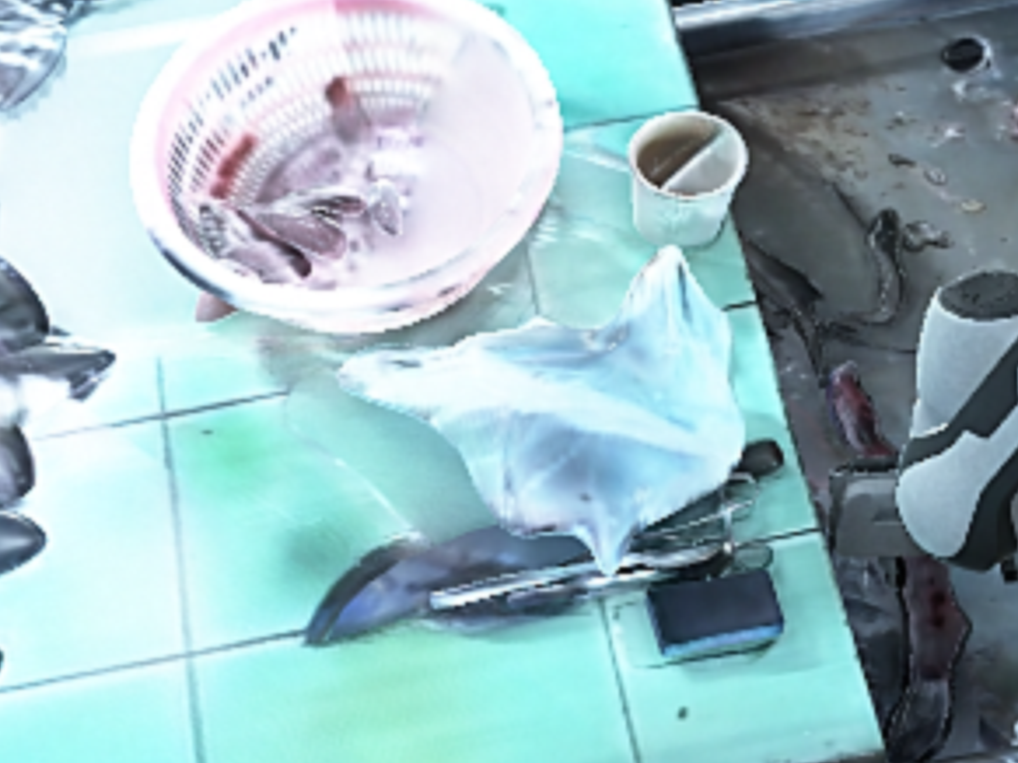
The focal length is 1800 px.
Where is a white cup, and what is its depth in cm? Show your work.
Location: (690, 180)
Opposite edges: (634, 182), (738, 182)
Size in pixels = 738 - 634 = 104 px
True size ≈ 7.9 cm
Distance = focal length × true size / size in pixels = 1800 × 7.9 / 104 = 136.7 cm
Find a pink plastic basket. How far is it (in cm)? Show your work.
Location: (407, 68)
Opposite edges: (150, 88), (538, 210)
Size in pixels = √((538 - 150)² + (210 - 88)²) = 407 px
True size ≈ 32.6 cm
Distance = focal length × true size / size in pixels = 1800 × 32.6 / 407 = 144.2 cm
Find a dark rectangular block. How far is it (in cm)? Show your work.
Location: (715, 617)
Opposite edges: (651, 624), (775, 600)
Size in pixels = √((775 - 651)² + (624 - 600)²) = 126 px
True size ≈ 8.9 cm
Distance = focal length × true size / size in pixels = 1800 × 8.9 / 126 = 127.1 cm
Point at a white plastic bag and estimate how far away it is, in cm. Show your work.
Location: (522, 425)
Opposite edges: (526, 325), (609, 573)
Size in pixels = √((609 - 526)² + (573 - 325)²) = 262 px
True size ≈ 19.5 cm
Distance = focal length × true size / size in pixels = 1800 × 19.5 / 262 = 134.0 cm
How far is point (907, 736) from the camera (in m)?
1.380
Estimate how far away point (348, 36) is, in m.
1.481
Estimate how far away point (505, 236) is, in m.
1.321
